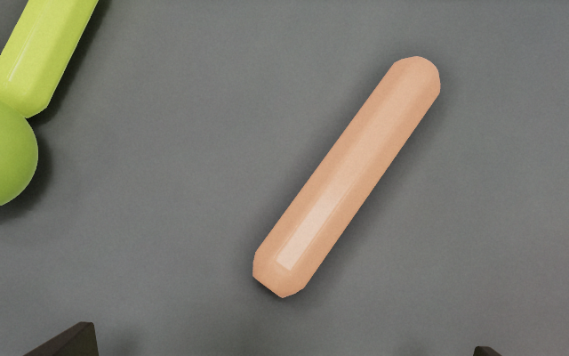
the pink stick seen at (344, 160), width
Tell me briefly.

Roughly 1.7 cm.

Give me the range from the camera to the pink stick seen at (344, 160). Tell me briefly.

Somewhere near 14.6 cm.

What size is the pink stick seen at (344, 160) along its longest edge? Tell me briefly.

Around 8.6 cm long.

